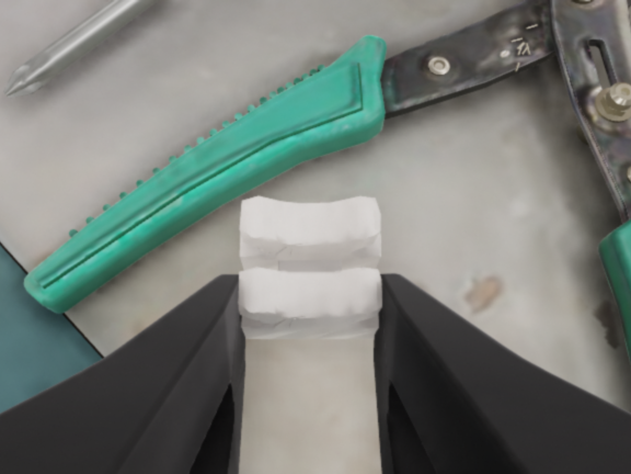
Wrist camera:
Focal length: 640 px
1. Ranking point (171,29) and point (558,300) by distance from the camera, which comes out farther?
point (171,29)
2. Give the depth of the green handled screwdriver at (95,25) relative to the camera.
roughly 13.2cm
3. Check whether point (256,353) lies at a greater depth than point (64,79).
no
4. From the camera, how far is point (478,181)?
roughly 13.1cm
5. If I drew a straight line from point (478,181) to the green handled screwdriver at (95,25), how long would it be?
roughly 8.6cm
